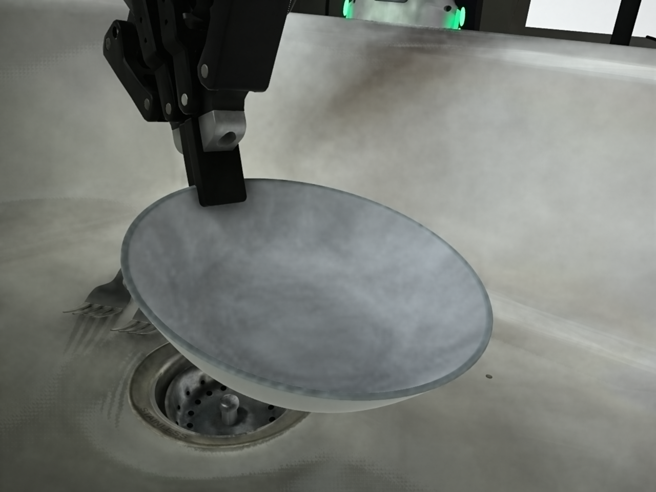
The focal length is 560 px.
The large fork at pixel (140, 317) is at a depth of 15.1 inches.
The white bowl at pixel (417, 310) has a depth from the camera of 9.3 inches.
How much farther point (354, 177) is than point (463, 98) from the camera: 2.8 inches.
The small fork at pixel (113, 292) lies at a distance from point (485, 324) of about 11.5 inches.
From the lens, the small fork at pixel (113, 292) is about 15.8 inches away.
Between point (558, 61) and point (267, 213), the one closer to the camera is point (267, 213).
